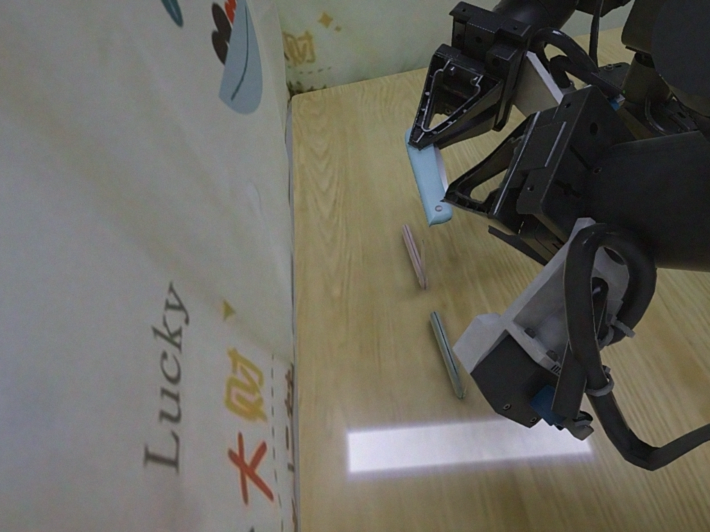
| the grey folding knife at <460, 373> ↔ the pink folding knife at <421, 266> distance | 12.9 cm. |
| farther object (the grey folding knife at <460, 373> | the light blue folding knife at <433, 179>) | The grey folding knife. |
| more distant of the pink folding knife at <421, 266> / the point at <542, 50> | The pink folding knife at <421, 266>. |
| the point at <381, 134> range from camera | 65.0 cm. |
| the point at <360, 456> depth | 36.4 cm. |
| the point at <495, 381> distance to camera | 18.2 cm. |
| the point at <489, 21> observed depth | 29.0 cm. |
